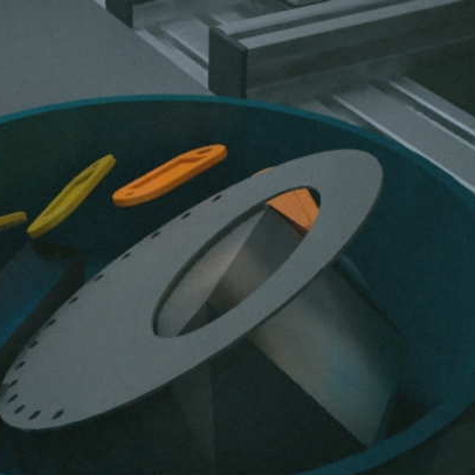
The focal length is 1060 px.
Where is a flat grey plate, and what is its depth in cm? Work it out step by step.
Position in the image: (85, 384)
Endpoints: (1, 417), (380, 164)
Size in pixels = sqrt((380 - 1)**2 + (417 - 164)**2) = 456 px
Physical size ~ 10.3 cm
Depth = focal length * physical size / size in pixels = 1060 * 10.3 / 456 = 23.9 cm
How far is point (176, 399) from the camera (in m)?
0.23
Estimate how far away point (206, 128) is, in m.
0.34
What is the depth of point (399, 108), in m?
0.46
